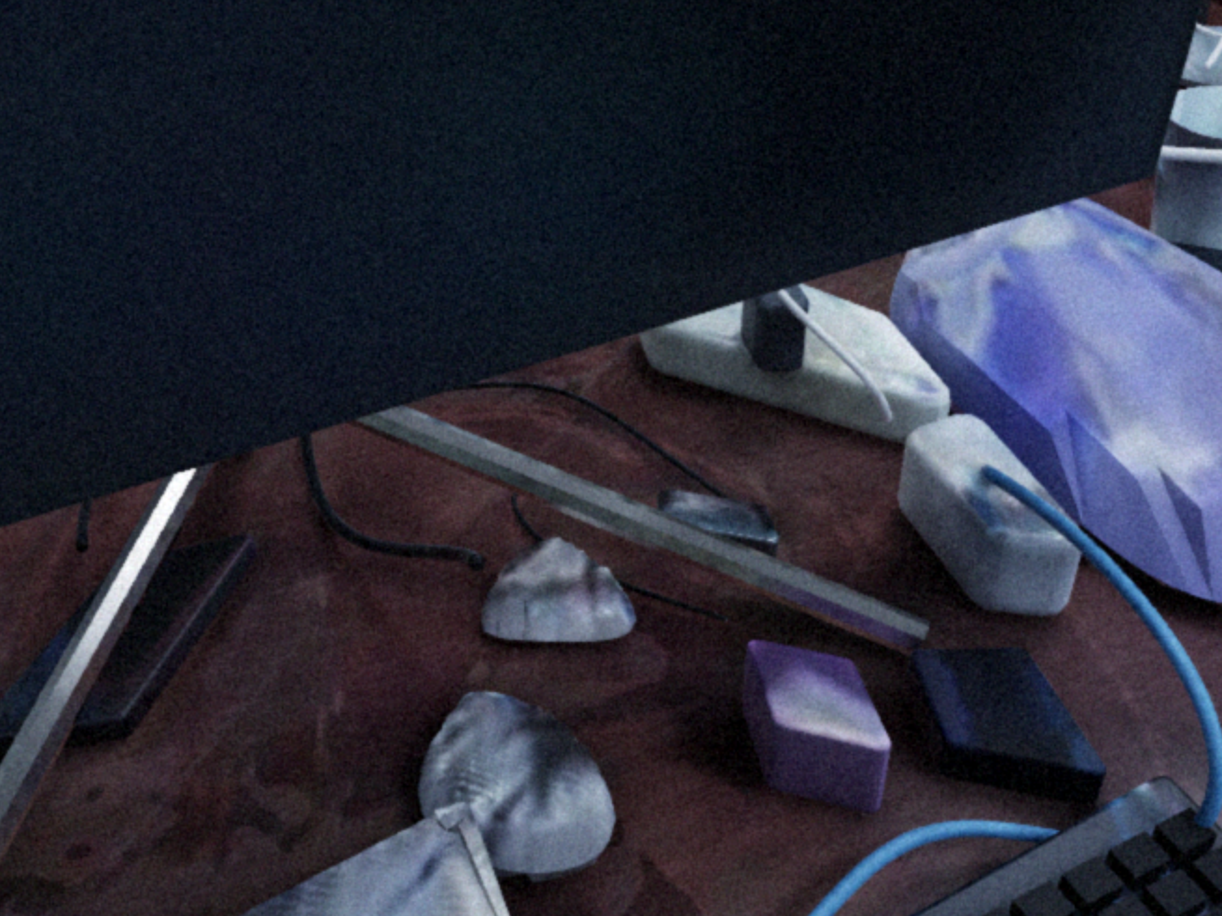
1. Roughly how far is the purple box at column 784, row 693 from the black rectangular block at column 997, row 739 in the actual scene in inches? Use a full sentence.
The purple box at column 784, row 693 and the black rectangular block at column 997, row 739 are 3.1in apart.
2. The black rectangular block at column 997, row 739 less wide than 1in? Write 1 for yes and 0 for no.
0
